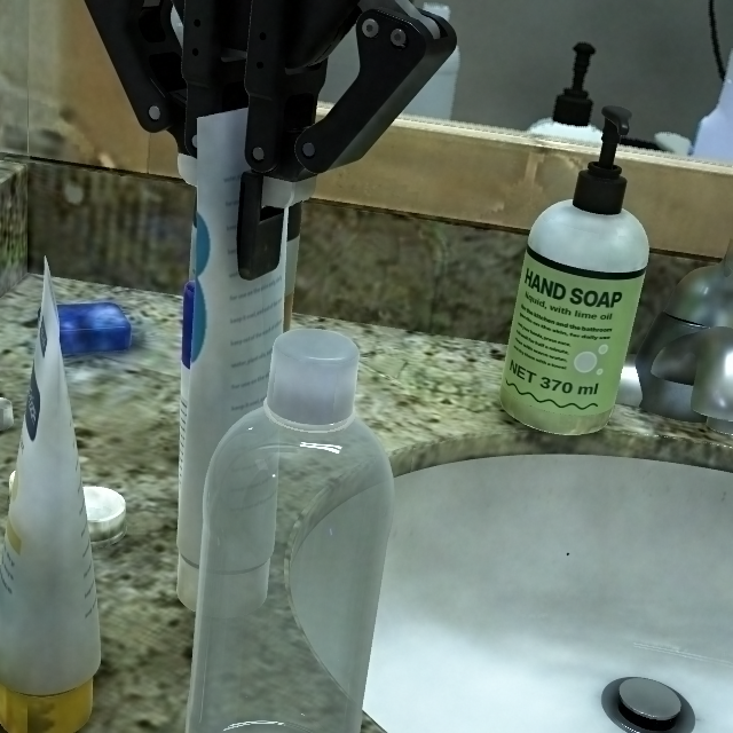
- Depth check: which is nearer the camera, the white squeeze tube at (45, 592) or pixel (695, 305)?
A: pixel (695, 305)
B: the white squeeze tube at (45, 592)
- B
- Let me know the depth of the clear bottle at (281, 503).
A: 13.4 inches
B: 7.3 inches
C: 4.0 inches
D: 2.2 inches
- A
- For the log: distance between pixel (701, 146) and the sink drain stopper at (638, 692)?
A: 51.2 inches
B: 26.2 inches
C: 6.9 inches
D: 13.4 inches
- D
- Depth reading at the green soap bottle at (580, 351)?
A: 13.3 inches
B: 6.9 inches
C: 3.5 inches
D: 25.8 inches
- D
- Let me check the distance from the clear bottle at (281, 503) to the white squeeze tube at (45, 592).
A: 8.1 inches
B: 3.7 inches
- B
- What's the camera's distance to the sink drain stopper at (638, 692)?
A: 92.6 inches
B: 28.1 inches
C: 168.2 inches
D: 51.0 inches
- B
